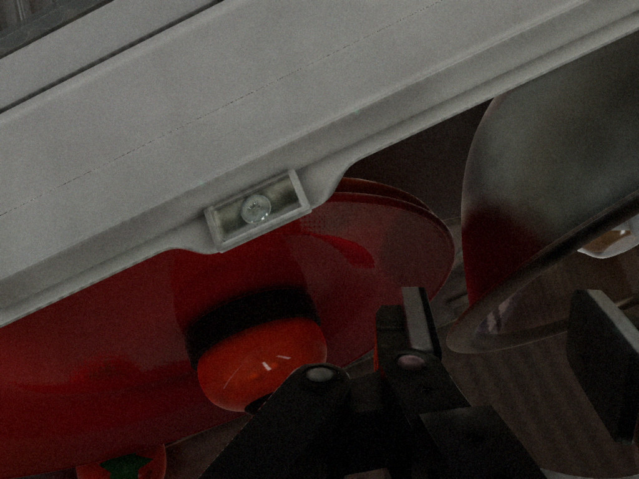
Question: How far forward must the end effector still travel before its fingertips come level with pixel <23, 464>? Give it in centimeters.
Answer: About 9.7 cm.

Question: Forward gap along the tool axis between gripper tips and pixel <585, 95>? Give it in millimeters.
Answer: About 15 mm.

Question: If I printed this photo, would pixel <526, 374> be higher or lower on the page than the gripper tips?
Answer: Lower.

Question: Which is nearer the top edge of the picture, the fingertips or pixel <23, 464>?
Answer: The fingertips.

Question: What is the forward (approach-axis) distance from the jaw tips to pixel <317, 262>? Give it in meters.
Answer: About 0.108 m.

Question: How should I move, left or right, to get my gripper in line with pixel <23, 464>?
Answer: Left.

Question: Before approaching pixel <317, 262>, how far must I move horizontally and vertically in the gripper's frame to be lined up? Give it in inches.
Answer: Left by 2.1 in, down by 1.0 in.

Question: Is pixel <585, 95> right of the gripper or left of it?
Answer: Right.

